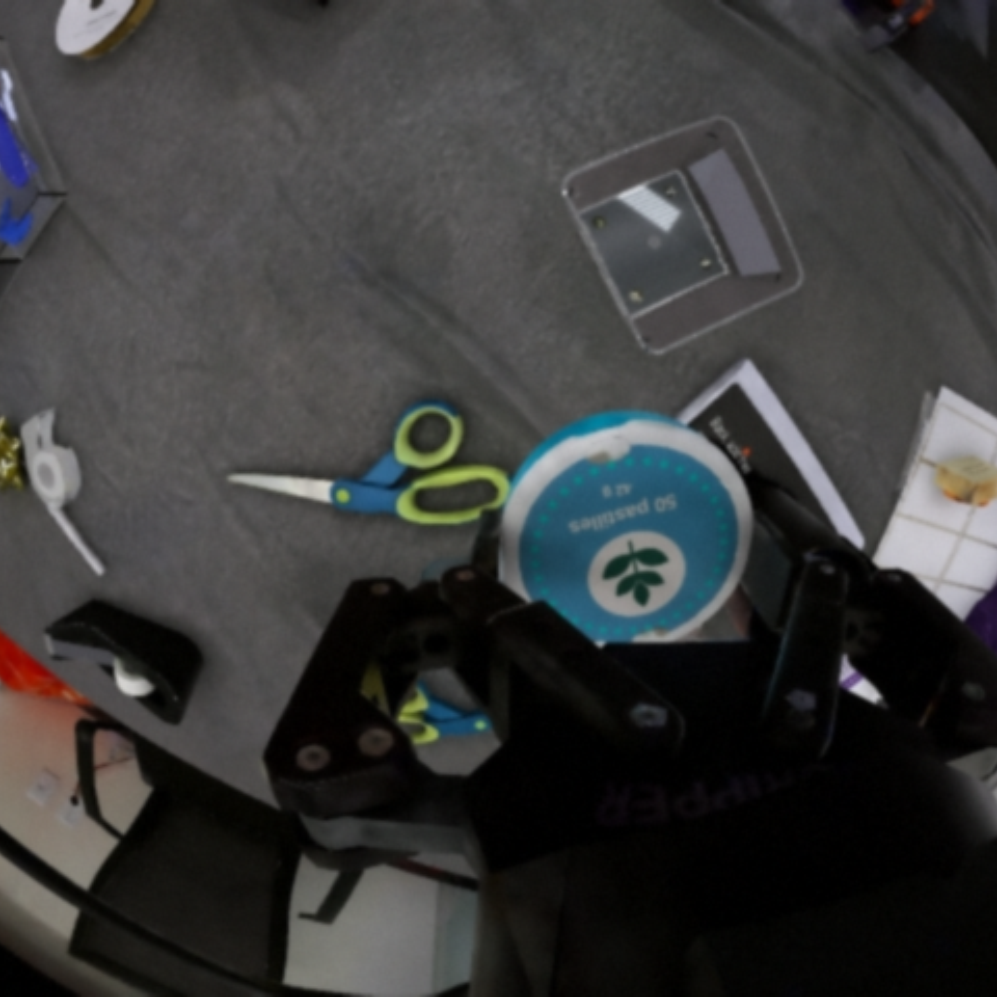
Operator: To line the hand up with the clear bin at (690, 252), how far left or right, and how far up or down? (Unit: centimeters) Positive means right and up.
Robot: 7.1, 10.2
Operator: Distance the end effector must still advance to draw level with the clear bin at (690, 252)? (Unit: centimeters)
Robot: 17.8
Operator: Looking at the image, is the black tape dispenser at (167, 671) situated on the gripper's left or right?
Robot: left
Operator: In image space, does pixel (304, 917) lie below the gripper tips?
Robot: yes
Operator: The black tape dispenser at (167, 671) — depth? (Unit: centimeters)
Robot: 34.5
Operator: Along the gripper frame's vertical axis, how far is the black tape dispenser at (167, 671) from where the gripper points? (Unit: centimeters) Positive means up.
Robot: -19.0
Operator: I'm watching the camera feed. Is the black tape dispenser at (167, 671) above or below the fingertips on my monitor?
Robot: below
